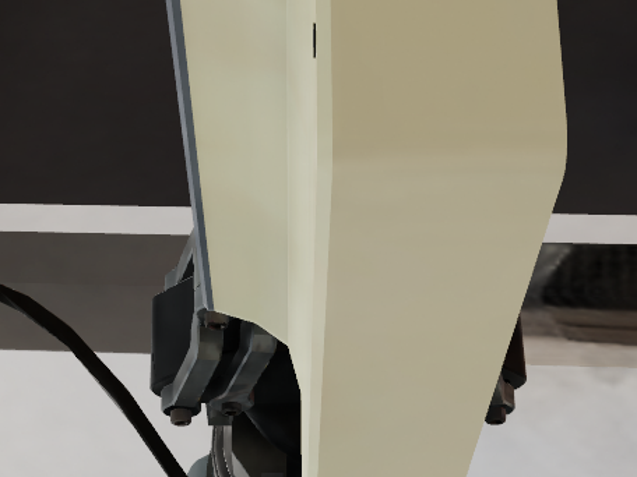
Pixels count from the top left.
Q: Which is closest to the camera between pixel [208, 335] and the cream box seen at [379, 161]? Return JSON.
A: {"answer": "cream box seen at [379, 161]"}
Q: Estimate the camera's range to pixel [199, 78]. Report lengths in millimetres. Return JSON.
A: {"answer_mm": 221}
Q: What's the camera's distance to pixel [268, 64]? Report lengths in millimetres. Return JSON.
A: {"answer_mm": 210}
